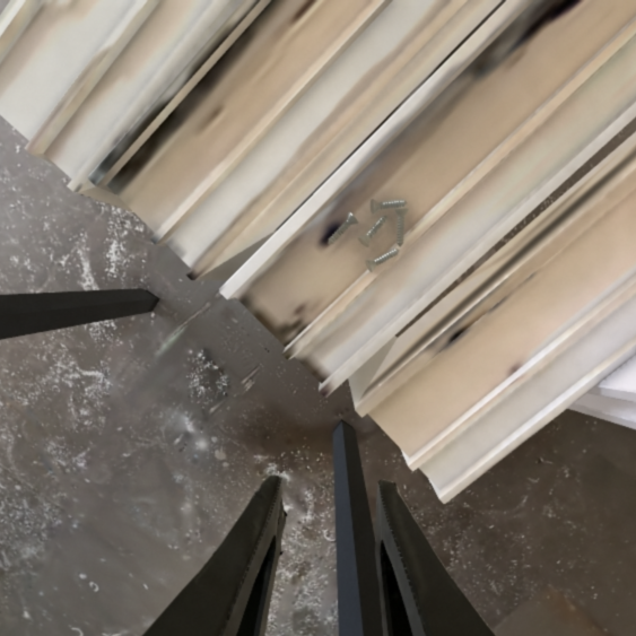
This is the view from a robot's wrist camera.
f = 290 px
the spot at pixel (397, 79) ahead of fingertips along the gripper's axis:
13 cm.
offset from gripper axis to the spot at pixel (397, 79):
Right: 3 cm, then up: 14 cm.
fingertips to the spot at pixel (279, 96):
Left: 3 cm, then up: 13 cm, then forward: 12 cm.
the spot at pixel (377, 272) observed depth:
16 cm.
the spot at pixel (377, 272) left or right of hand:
Right.
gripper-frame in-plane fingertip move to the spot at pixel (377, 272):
Right: 2 cm, then up: 5 cm.
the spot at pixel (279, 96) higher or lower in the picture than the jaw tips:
Higher.
